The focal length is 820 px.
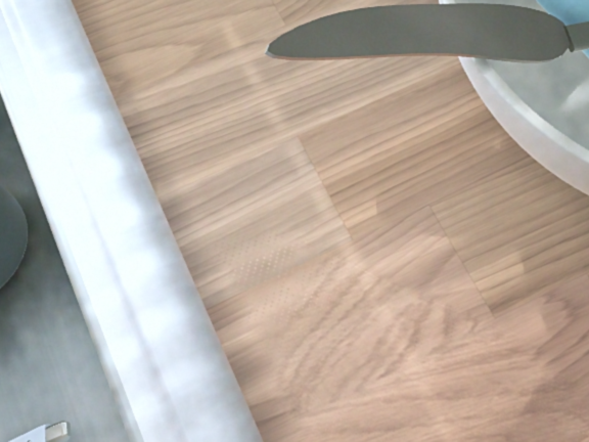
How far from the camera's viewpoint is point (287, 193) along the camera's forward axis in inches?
12.80

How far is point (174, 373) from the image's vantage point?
0.289m

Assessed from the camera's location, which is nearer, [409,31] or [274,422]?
[409,31]

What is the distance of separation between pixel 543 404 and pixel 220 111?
6.76 inches

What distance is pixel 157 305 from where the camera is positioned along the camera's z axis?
0.299 m

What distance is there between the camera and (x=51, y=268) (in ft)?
1.714

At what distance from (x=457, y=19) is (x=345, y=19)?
39mm

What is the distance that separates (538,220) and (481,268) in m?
0.030

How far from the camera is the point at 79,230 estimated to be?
0.317m

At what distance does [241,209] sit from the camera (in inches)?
12.77

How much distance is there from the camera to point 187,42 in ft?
1.170

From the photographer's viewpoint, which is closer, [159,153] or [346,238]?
[346,238]

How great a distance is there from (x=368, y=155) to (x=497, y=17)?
0.095 meters

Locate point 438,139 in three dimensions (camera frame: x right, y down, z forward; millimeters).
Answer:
(58, -33, 328)

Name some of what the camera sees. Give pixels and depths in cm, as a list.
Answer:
- knife [399,39]: 22.6 cm

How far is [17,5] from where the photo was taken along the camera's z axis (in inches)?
14.01

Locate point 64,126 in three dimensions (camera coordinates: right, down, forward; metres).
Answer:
(-0.092, -0.038, 0.331)

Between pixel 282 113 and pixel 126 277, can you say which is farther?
pixel 282 113
